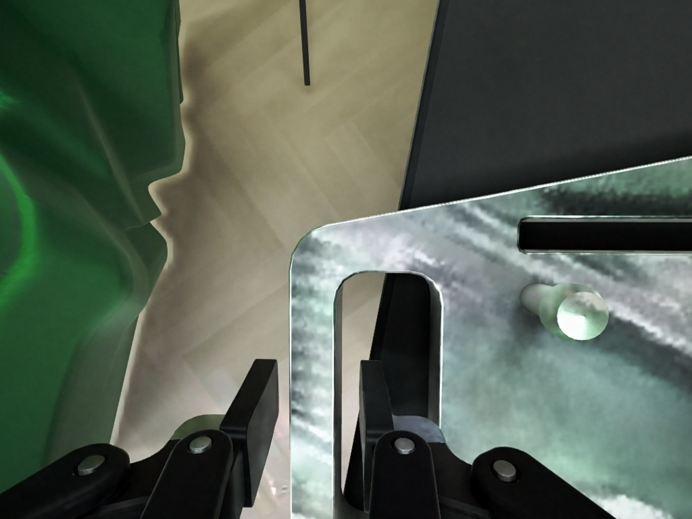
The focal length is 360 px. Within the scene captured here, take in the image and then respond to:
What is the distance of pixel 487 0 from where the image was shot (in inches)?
4.51

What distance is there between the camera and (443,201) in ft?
0.393

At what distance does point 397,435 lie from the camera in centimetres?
7.6

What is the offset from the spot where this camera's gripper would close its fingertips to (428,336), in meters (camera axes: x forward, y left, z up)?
(0.003, -0.037, 0.016)

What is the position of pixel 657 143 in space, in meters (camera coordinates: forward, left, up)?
(0.113, -0.098, 0.036)

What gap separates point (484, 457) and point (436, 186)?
8.0cm

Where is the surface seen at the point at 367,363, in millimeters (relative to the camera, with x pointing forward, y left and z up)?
(114, -7, -33)

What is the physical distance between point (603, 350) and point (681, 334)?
0.066 feet

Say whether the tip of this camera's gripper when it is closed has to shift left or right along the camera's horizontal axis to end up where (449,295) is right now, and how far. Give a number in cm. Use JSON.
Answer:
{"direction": "right", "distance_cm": 3.8}

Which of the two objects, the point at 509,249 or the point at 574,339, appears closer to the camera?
the point at 574,339

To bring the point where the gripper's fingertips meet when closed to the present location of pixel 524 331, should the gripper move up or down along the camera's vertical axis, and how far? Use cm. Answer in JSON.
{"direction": "up", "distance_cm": 2.3}

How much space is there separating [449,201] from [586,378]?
0.213ft

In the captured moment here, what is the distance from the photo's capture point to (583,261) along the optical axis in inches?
3.83

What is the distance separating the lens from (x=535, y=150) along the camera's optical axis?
11.6 cm

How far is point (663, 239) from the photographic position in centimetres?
11.4

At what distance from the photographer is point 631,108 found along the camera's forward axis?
11.3cm

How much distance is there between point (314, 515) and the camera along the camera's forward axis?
0.109 metres

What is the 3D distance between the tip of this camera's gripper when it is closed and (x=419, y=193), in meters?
0.073

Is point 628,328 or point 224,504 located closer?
point 224,504

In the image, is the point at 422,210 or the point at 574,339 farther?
the point at 422,210

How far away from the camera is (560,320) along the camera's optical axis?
0.250 ft

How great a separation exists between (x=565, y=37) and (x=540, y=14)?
0.42 inches

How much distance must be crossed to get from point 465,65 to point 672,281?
0.086 m

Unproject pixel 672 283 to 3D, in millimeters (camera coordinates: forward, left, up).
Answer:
(96, -87, -6)

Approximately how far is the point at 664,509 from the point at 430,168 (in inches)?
4.65
